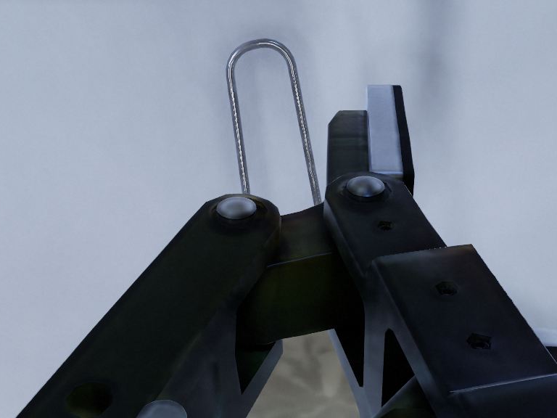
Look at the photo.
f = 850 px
From where the picture was taken, the spot at pixel (220, 226) is about 115 millimetres away.
The straight-line distance between the spot at pixel (500, 394) and the spot at pixel (12, 159) is 194 millimetres.
Of the spot at pixel (512, 221) and the spot at pixel (421, 285), the camera is farther from the spot at pixel (512, 221).
The distance between the lens and the spot at pixel (500, 394) is 77 millimetres.
The spot at pixel (452, 41) sits 228 millimetres from the camera.
distance from the spot at pixel (421, 285) to the spot at pixel (220, 226) is roughly 32 millimetres
Measured point to point, the spot at pixel (78, 25) and the spot at pixel (512, 221) are 133 millimetres apart.
